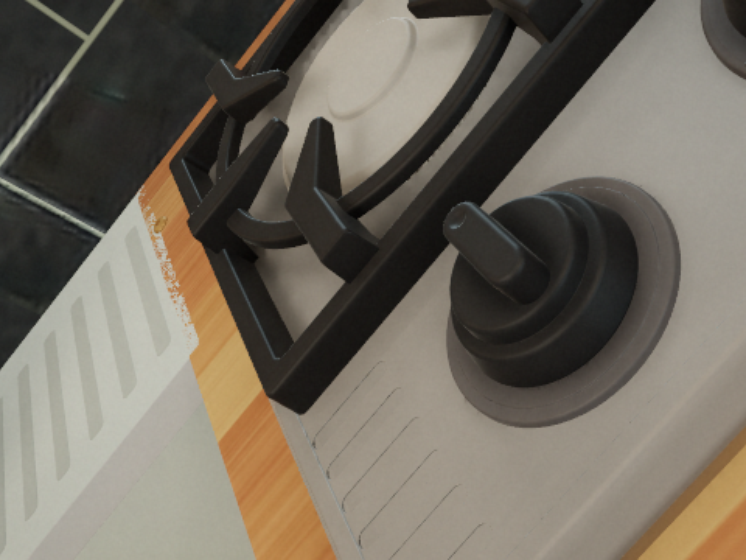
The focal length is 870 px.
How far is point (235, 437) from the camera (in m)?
0.23
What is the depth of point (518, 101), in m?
0.17
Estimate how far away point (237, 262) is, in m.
0.23
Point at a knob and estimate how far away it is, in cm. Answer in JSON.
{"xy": [544, 290], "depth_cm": 13.7}
